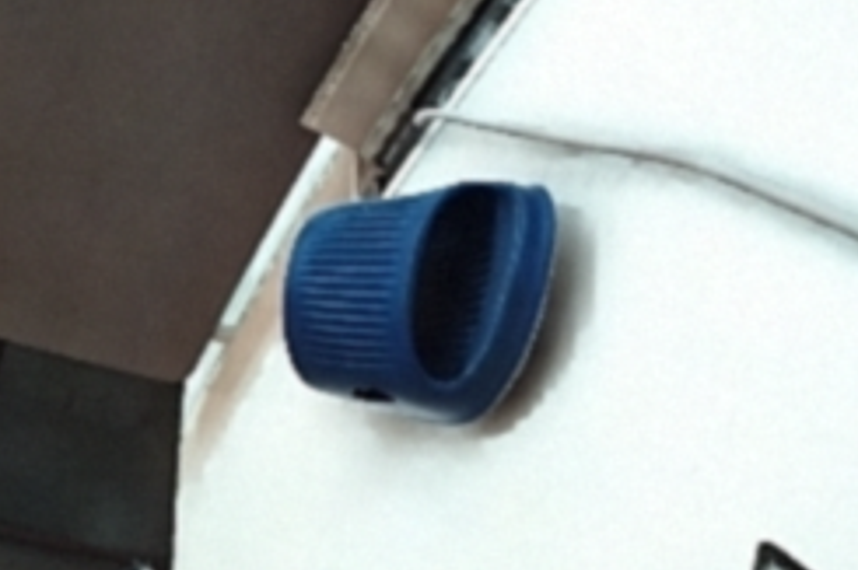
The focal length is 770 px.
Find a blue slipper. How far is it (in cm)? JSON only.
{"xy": [421, 288], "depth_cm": 40.4}
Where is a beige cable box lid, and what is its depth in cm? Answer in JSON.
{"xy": [393, 40], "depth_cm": 54.8}
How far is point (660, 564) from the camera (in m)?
0.239
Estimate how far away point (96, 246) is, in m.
0.672
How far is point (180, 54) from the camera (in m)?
0.552
